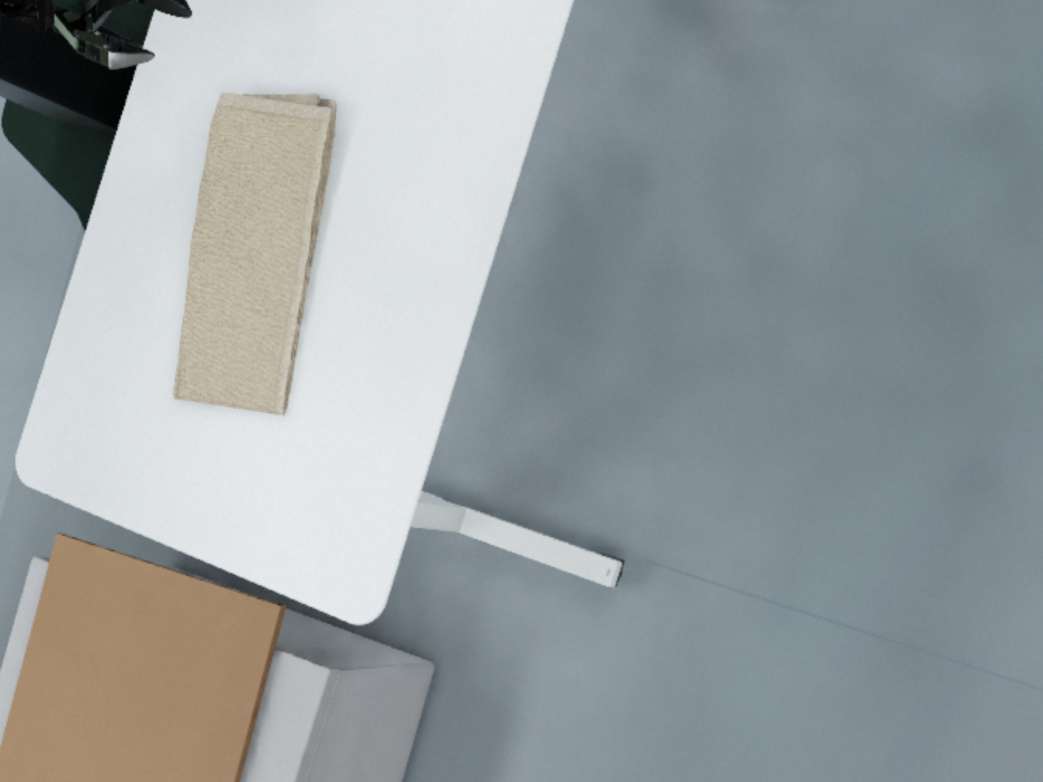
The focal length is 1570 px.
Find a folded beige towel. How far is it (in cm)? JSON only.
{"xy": [223, 342], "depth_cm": 195.8}
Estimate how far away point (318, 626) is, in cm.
267.2
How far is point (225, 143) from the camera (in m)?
1.971
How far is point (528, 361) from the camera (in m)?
2.633
